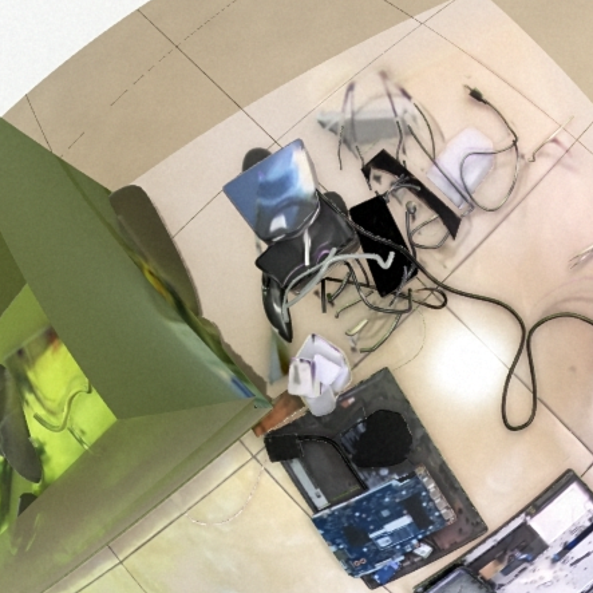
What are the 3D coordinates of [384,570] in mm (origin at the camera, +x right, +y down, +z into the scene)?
(125, 449, 611)

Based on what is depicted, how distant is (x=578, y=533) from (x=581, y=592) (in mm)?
122

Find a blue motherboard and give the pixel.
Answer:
(386, 509)

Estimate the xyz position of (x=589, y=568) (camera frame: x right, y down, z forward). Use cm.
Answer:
(45.4, 47.4, 51.9)

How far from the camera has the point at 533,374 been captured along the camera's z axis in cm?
60.2

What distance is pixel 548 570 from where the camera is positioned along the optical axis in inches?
21.27

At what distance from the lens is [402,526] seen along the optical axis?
0.608 m

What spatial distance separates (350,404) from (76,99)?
3.102 ft

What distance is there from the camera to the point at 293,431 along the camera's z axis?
684mm

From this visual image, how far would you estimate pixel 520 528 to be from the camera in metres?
0.566

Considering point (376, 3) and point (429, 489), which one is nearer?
point (429, 489)

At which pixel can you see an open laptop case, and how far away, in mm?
(557, 537), 547 mm

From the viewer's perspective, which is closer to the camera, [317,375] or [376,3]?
[317,375]

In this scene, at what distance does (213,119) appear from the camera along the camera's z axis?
817 mm

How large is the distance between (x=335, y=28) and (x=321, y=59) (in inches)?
3.43

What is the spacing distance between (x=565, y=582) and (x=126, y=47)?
1450mm

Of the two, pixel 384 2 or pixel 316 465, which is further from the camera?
pixel 384 2

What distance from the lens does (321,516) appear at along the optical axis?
648 mm

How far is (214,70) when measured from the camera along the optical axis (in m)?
0.840
